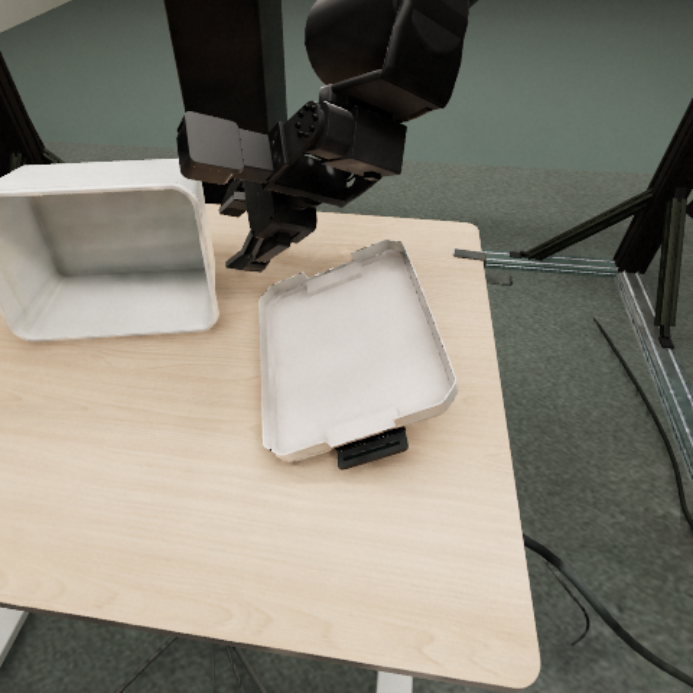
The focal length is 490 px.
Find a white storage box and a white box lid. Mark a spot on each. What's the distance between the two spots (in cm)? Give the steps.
White storage box: pixel (124, 256), depth ≈ 64.7 cm
White box lid: pixel (319, 332), depth ≈ 54.8 cm
Offset across the image ≈ 27.7 cm
Depth offset = 64.7 - 54.8 = 9.9 cm
Distance = √(offset across the image² + depth offset²) = √(27.7² + 9.9²) = 29.4 cm
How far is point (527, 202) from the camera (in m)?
1.972
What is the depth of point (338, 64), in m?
0.411
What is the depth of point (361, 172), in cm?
44.8
